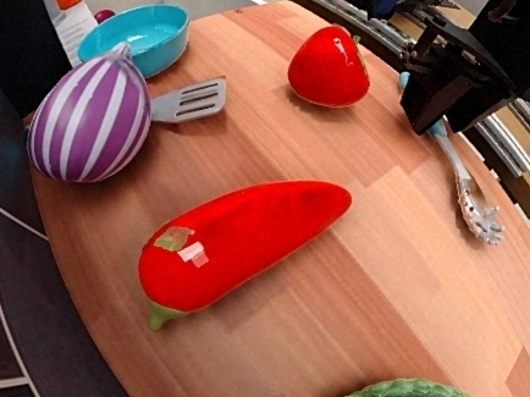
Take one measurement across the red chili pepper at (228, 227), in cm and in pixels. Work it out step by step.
True size ≈ 2.8 cm
Edges: (211, 200), (257, 273)
Apparent size = sqrt((257 - 211)^2 + (273 - 200)^2) = 86 px
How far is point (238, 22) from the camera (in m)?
0.158
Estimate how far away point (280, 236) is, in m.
0.085
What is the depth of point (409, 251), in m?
0.121
